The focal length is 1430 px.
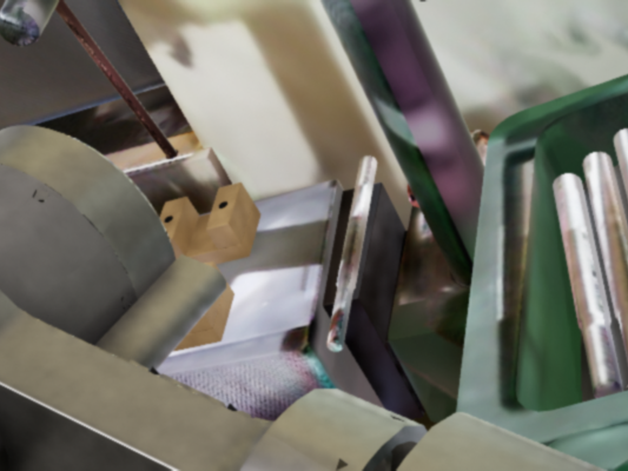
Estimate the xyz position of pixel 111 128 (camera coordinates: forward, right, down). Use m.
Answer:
(1.157, -0.164, -0.086)

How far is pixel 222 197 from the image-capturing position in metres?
0.707

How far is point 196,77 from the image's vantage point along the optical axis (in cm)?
73.0

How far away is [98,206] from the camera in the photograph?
0.312 meters

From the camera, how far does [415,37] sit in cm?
58.1

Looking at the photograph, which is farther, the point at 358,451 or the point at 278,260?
the point at 278,260

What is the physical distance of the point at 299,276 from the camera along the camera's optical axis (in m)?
0.672

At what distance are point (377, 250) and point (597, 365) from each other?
204 mm

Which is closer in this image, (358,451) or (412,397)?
(358,451)

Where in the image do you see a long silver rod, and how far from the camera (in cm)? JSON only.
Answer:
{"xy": [361, 197], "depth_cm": 69.3}

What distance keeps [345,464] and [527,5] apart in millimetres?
457

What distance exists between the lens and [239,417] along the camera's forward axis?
0.269 meters

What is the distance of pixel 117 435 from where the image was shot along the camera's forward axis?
26.5cm

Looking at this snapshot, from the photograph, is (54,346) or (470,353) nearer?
(54,346)

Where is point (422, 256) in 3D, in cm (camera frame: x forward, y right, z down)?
(69.1, 5.2, 1.0)

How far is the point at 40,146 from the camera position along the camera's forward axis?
12.51 inches

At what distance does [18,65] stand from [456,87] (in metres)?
0.261

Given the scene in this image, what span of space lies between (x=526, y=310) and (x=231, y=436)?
11.22 inches
